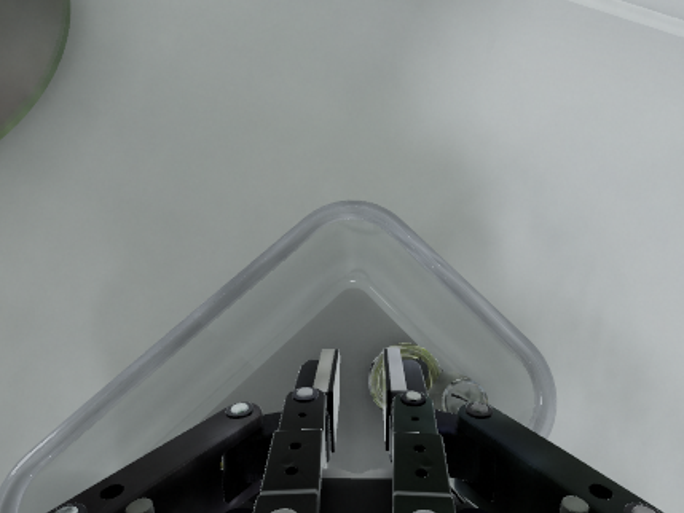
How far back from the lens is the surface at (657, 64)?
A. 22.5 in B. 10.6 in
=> B
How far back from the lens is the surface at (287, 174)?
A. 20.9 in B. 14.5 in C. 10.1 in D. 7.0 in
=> C
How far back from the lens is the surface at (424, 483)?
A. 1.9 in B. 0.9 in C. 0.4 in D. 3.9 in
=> D
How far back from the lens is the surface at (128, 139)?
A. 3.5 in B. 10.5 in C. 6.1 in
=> B
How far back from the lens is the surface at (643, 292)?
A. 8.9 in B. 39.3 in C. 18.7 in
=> A
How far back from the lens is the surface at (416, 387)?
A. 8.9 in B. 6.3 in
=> B
